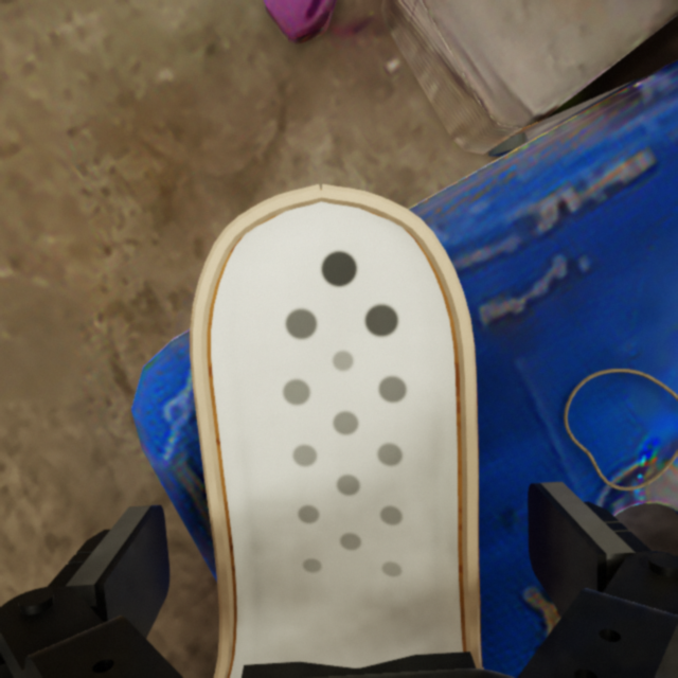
Operator: Determine whether the point at (481, 127) is positioned farther from the camera than the point at (253, 529). Format: JSON
Robot: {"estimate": true}
Operator: need distance the point at (378, 655) to the point at (446, 42)
Use centimeters. Format: JSON
Robot: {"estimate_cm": 26.2}
Operator: Measure how much further back the point at (378, 655) is relative to the point at (528, 672). Use centimeters. Format: JSON
Robot: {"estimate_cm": 10.6}
Operator: Of the point at (446, 42) and the point at (428, 72), which has the smaller depth? Format: JSON
Robot: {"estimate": "point at (446, 42)"}
